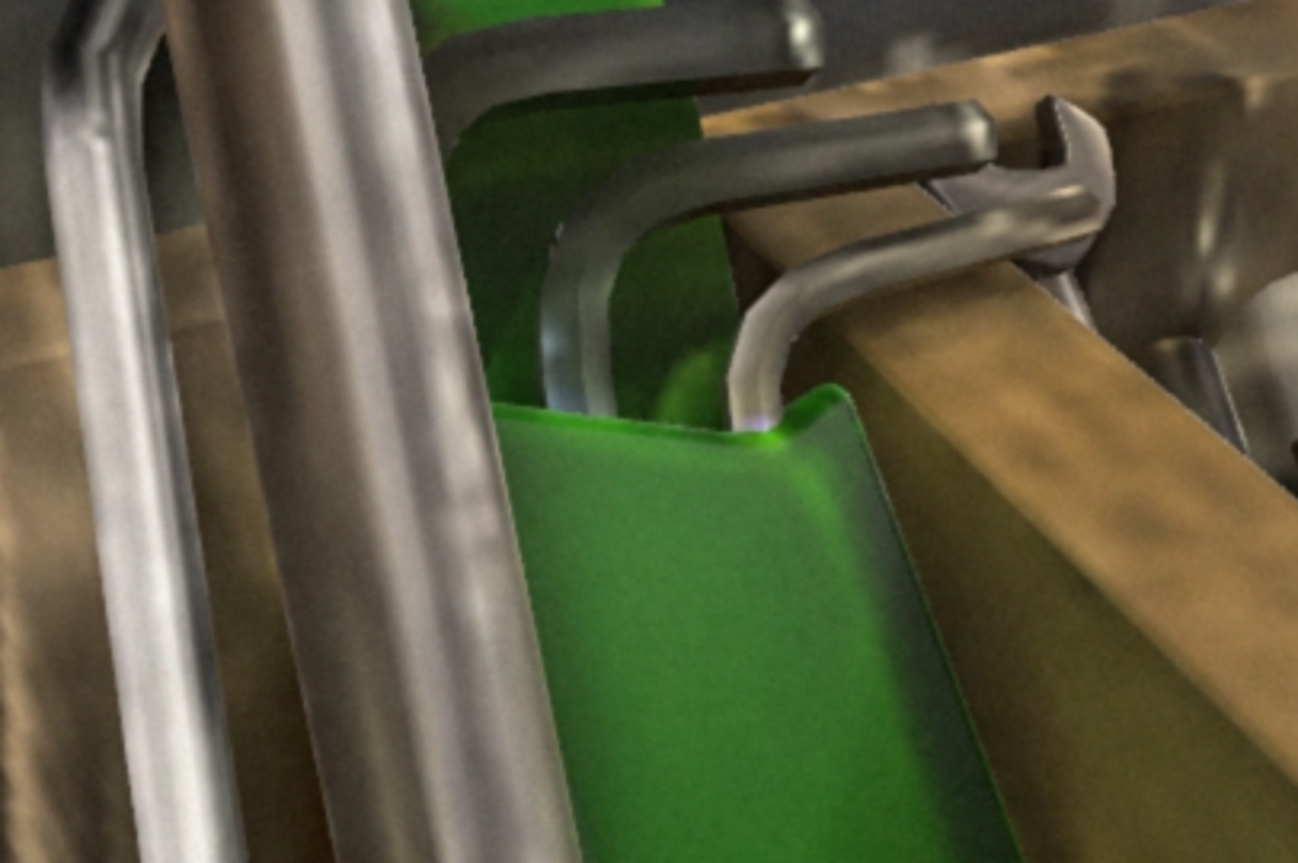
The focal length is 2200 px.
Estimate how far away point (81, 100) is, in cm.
15.5
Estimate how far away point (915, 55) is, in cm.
19.4
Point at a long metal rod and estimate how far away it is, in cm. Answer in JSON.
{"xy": [375, 266], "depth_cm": 11.5}
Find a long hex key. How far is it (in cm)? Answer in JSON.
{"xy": [158, 548], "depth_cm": 14.7}
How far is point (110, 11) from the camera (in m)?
0.16
